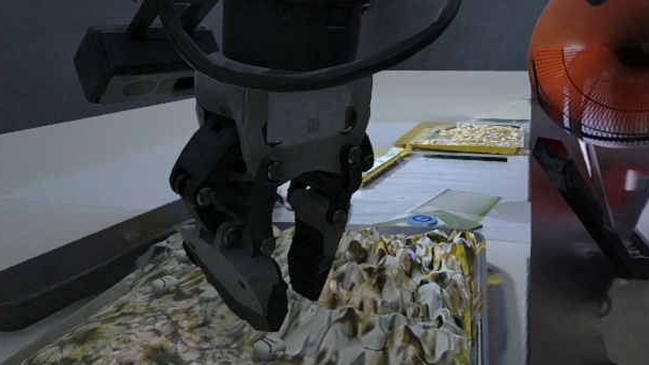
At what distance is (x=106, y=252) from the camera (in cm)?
50.0

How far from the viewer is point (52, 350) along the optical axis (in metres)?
0.317

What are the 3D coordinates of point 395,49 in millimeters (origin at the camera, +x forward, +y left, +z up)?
(189, -23, 43)

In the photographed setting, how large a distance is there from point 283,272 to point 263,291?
140 mm

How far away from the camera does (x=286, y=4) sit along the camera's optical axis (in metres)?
0.214

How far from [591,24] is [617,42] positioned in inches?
2.47

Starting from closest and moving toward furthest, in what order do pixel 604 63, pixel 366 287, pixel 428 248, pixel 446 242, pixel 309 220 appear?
pixel 309 220, pixel 366 287, pixel 428 248, pixel 446 242, pixel 604 63

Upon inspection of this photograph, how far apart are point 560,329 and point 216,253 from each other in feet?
5.879

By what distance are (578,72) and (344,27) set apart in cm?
111.2

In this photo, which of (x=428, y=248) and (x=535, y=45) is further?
(x=535, y=45)

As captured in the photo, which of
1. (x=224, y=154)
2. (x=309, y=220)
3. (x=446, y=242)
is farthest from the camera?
(x=446, y=242)

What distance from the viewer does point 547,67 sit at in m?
1.225

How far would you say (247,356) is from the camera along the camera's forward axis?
1.008 ft

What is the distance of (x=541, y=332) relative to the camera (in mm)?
1786

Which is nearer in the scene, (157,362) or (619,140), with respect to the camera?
(157,362)

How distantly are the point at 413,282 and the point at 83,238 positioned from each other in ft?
0.908

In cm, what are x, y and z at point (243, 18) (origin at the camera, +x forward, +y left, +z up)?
(22.1, 3.0, 6.2)

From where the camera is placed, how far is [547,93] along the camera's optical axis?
1250 mm

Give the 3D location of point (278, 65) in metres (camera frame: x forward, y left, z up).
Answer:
(0.222, 0.018, 0.044)

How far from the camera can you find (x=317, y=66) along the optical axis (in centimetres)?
22.5

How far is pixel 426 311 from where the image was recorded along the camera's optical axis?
1.130ft

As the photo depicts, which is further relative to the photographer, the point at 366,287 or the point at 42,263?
the point at 42,263

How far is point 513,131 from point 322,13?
0.846 meters
